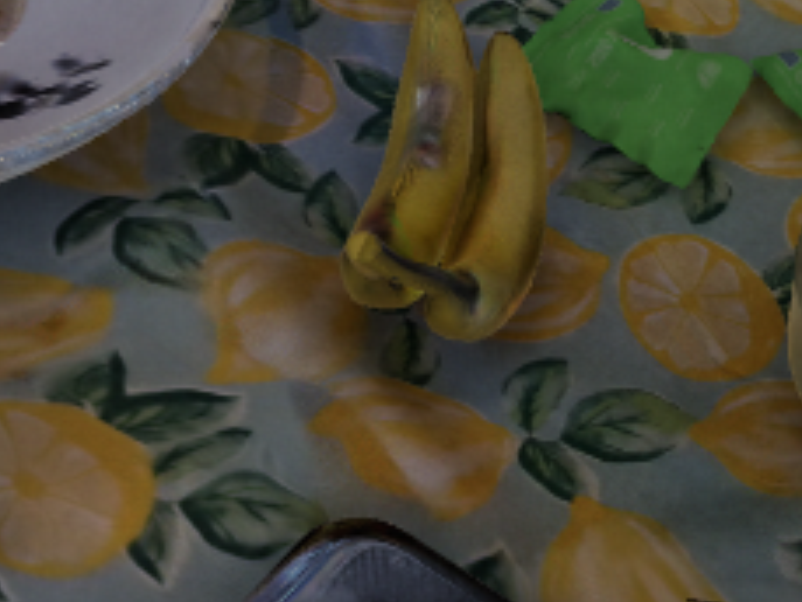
What's the minimum gripper opening that fits around the bananas?
Options: 31 millimeters | 67 millimeters
Answer: 67 millimeters
Calculate the distance from the green packet at (670, 99) to the bananas at (488, 215).
Options: 211 millimeters | 94 millimeters | 62 millimeters | 141 millimeters
Answer: 141 millimeters
